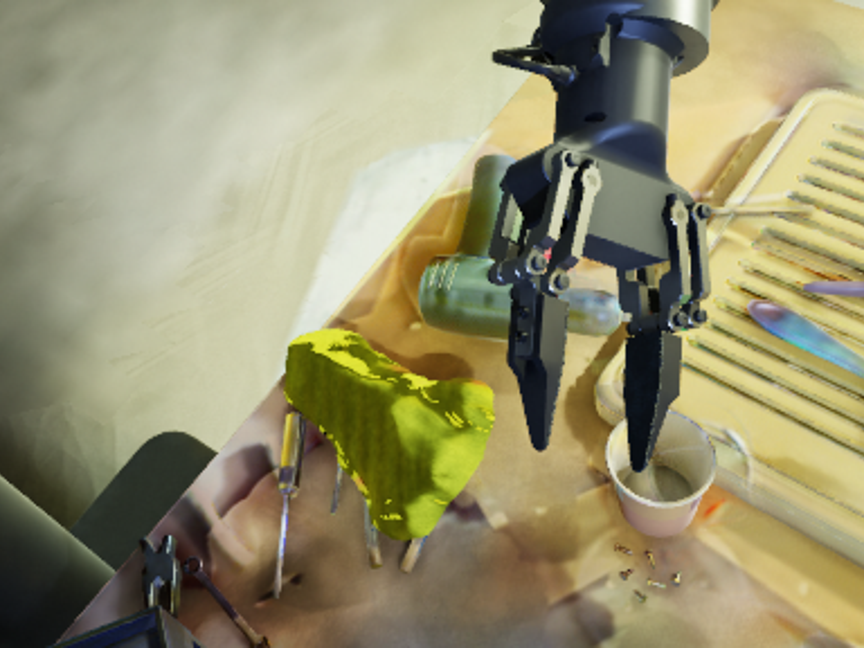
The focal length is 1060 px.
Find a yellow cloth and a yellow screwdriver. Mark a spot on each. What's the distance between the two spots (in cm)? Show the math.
Yellow cloth: pixel (390, 428), depth ≈ 83.0 cm
Yellow screwdriver: pixel (291, 478), depth ≈ 86.6 cm
Offset in the image plane ≈ 9.1 cm
Depth offset = 86.6 − 83.0 = 3.6 cm
Straight-line distance = √(offset in the image plane² + depth offset²) = √(9.1² + 3.6²) = 9.8 cm
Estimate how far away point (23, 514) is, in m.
0.93
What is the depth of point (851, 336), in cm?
82.6
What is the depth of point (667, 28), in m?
0.45
